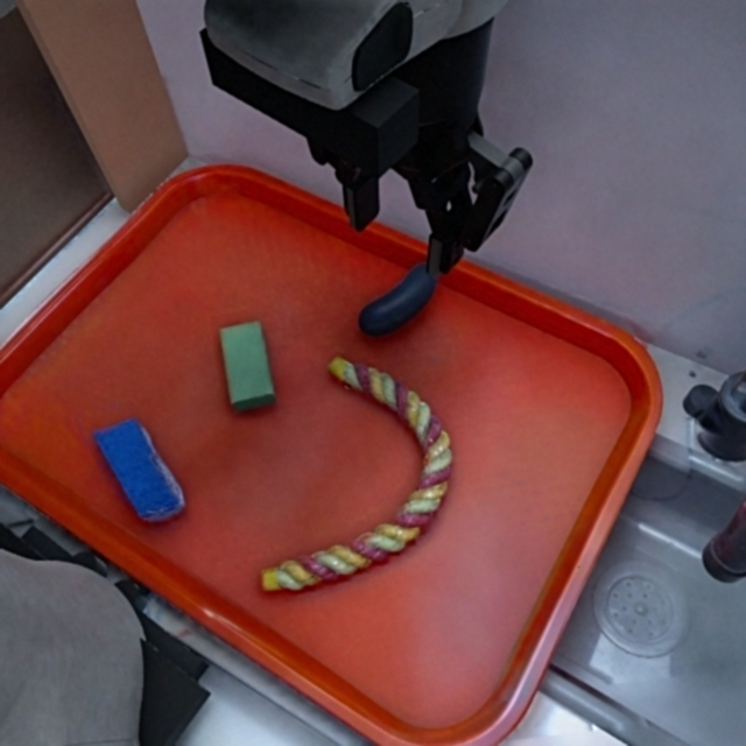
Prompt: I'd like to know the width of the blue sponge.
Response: Roughly 2.8 centimeters

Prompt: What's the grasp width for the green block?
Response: Roughly 2.9 centimeters

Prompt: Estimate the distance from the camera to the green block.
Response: Roughly 48.8 centimeters

